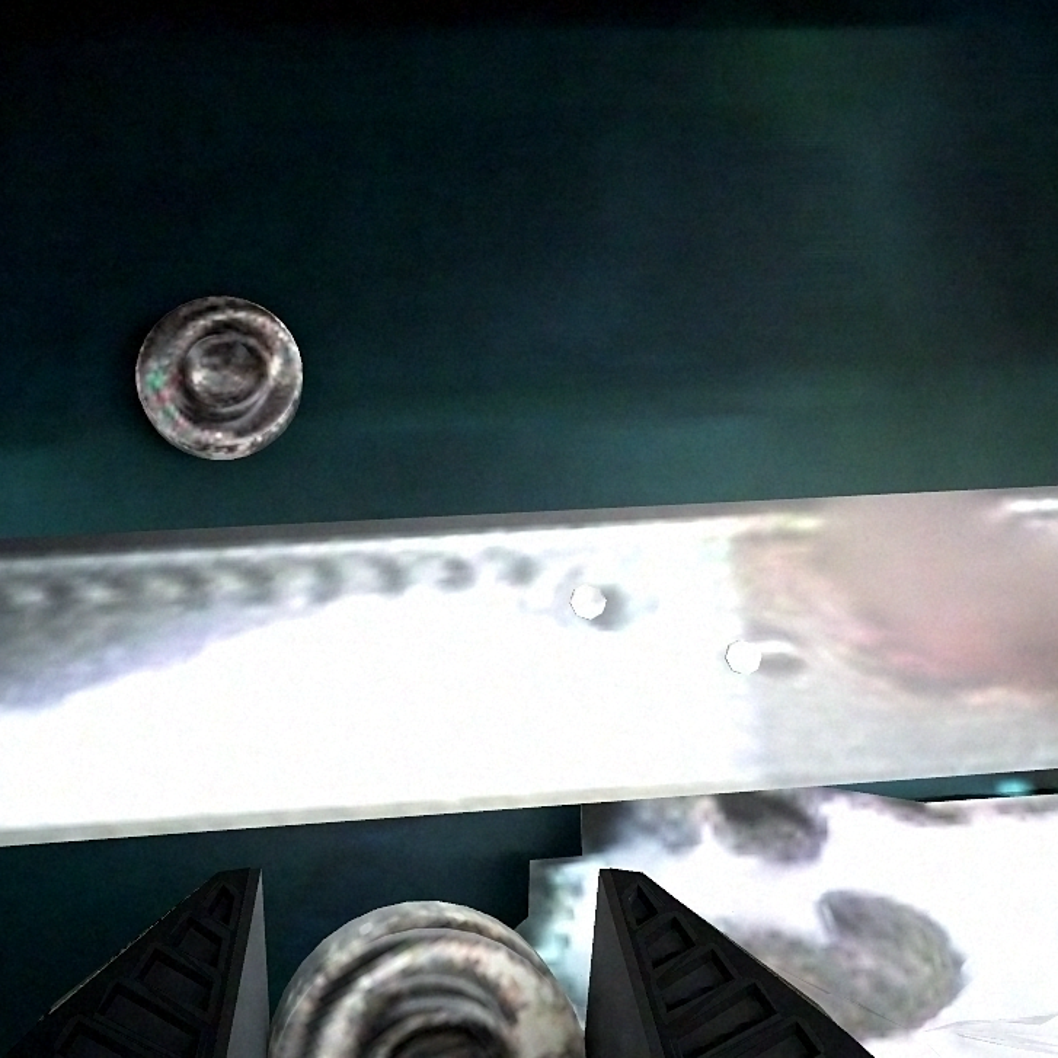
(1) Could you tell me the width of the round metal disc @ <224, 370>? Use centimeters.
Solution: 3.5 cm
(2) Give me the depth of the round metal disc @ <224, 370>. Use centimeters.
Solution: 22.6 cm
